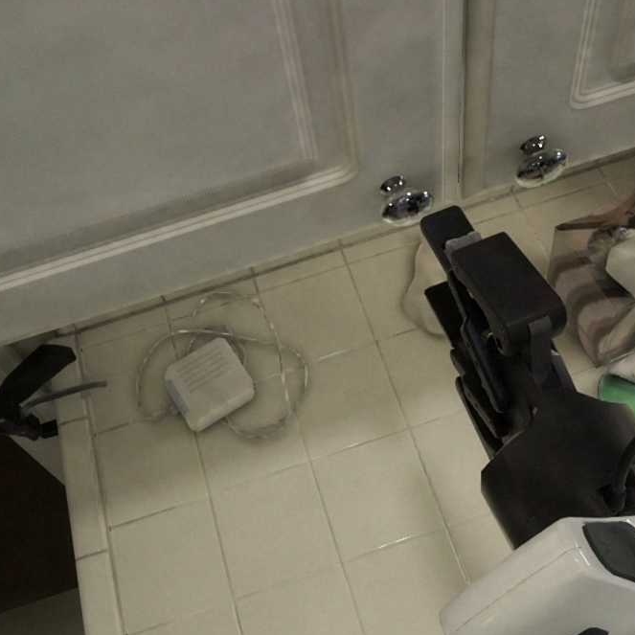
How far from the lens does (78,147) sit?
401 mm

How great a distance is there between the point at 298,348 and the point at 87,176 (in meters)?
0.615

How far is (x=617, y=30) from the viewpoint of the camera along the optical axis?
44.4 centimetres

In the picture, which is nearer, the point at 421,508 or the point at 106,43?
the point at 106,43

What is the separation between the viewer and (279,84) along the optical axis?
40.4 cm

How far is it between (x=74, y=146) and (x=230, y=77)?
0.254ft

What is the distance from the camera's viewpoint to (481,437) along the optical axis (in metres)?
0.464

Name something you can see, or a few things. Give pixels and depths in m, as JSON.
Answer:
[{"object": "power adapter cord", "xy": [282, 362], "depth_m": 0.919}, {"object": "white power adapter", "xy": [215, 386], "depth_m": 0.975}]

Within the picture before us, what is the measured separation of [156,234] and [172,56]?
0.123 m

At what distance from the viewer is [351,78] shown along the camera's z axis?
1.358ft

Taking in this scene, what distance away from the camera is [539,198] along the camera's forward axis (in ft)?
3.535

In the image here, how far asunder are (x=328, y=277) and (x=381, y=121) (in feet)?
2.024

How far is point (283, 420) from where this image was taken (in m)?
0.977

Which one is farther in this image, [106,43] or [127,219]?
[127,219]

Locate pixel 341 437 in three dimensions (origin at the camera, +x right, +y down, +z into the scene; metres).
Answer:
(0.026, 0.128, 0.961)

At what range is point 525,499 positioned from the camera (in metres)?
0.356

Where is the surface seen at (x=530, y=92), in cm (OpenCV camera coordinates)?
(11.1, -11.8, 46.1)

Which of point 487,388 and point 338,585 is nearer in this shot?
point 487,388
